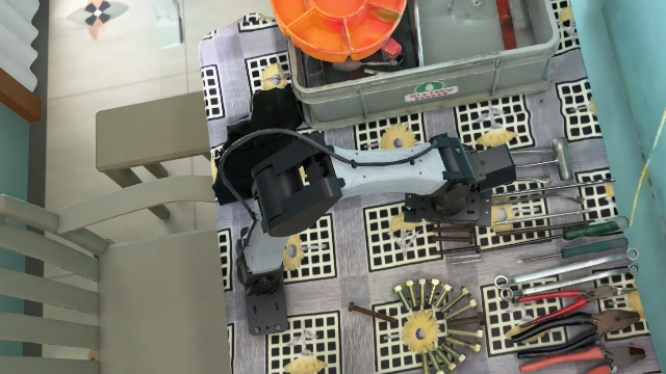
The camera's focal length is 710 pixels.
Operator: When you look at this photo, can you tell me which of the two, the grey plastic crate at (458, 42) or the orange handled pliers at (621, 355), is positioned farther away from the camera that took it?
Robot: The grey plastic crate
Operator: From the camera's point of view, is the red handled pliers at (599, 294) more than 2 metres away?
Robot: No
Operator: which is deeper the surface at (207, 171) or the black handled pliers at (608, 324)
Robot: The surface at (207, 171)
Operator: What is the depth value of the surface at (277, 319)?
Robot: 1.24 metres
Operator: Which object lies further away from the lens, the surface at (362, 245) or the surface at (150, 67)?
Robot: The surface at (150, 67)
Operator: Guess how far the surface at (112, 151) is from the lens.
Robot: 1.70 metres
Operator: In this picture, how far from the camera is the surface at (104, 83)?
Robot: 2.30 metres
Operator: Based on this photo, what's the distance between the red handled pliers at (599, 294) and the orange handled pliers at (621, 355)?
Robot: 0.10 metres
